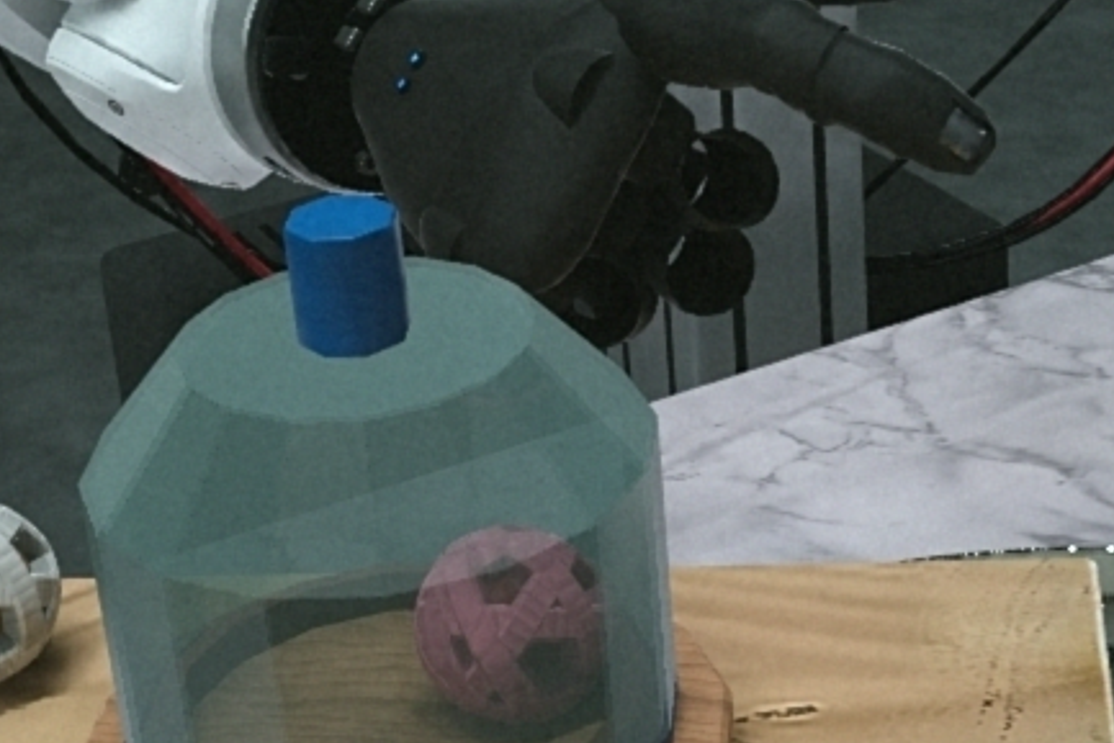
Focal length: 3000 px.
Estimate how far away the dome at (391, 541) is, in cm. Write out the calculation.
Physical size ~ 11.1 cm
Opposite edges: (92, 564), (666, 520)
Size in the image = sqrt((666 - 92)**2 + (564 - 520)**2) = 576 px
Depth = focal length * physical size / size in the image = 3000 * 11.1 / 576 = 57.8 cm
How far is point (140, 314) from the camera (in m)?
1.519
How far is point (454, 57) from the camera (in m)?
0.749
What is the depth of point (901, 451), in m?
1.119
